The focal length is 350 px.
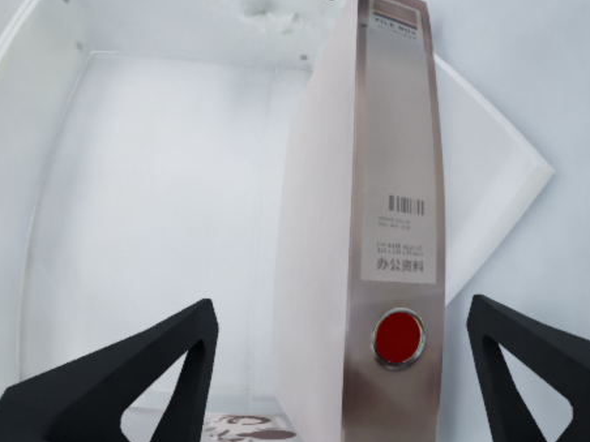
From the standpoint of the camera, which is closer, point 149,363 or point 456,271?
point 149,363

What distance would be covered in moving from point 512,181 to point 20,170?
2.107 feet

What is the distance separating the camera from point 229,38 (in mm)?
616

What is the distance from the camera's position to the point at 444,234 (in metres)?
0.18

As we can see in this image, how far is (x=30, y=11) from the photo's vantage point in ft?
1.18

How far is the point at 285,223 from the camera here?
14.02 inches

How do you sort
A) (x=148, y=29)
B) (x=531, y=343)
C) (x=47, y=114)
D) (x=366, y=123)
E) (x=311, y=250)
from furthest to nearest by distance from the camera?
(x=148, y=29) > (x=47, y=114) > (x=311, y=250) > (x=366, y=123) > (x=531, y=343)

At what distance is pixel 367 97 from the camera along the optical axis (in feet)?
0.60

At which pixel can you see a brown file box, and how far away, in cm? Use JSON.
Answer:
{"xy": [340, 228], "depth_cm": 18.2}

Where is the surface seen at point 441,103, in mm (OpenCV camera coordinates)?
(89, -74, 196)

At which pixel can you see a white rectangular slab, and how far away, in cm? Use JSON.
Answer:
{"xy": [499, 171], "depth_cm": 14.2}

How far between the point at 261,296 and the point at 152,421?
30.4 cm

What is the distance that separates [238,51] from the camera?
65.1 cm

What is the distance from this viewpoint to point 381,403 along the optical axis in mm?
150

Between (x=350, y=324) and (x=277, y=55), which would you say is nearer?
(x=350, y=324)

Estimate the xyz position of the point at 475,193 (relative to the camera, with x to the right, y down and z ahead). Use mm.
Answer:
(89, -15, 158)

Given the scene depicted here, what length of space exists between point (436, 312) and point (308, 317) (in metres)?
0.09

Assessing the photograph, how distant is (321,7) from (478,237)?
0.54 meters

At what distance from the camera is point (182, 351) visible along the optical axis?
0.09 meters
